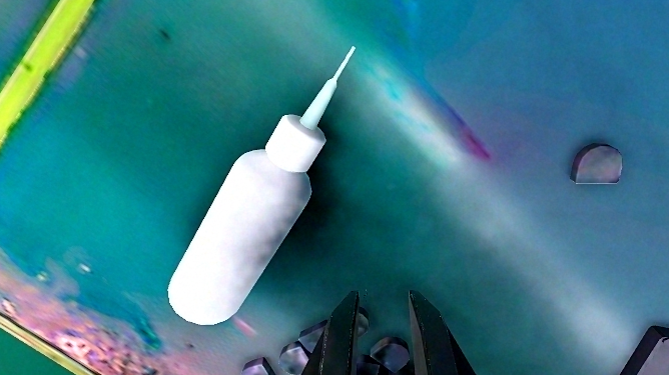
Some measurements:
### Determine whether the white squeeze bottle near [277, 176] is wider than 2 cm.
Yes.

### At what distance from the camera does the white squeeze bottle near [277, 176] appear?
Approx. 11.9 cm.

